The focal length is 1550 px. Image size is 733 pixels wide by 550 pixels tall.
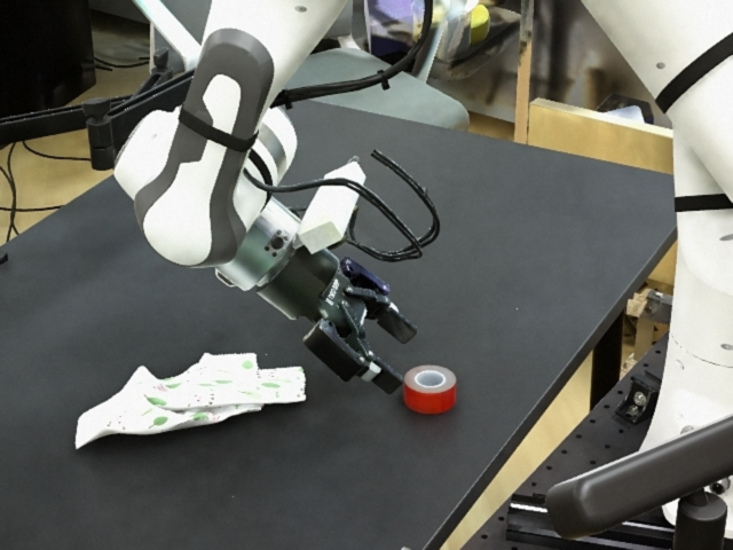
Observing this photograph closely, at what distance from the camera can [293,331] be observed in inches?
65.53

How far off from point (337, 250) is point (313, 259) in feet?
1.145

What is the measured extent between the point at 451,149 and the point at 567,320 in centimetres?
45.7

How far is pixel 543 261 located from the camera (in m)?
1.797

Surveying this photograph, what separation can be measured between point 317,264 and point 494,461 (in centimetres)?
25.0

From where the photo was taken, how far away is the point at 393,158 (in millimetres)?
2046

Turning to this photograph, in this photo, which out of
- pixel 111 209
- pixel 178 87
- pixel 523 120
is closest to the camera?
pixel 178 87

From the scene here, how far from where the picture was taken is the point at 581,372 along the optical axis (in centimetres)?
293.7

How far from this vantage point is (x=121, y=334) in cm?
166.2

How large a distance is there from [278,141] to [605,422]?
0.424 m

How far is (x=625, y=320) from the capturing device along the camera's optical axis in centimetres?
296.2

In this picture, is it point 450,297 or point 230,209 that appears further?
point 450,297

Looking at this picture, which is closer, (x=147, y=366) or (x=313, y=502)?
(x=313, y=502)

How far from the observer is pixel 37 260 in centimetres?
180.7

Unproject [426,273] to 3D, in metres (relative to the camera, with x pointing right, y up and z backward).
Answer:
(0.069, 0.002, -1.775)

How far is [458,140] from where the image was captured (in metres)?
2.096

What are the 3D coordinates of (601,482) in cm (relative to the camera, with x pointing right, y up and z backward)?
(12.2, -10.7, -80.2)

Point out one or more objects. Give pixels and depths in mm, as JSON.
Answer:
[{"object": "white crumpled cloth", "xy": [179, 398], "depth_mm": 1480}, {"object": "red tape roll", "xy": [423, 384], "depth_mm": 1553}, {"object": "light stand", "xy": [527, 21], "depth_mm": 2663}]
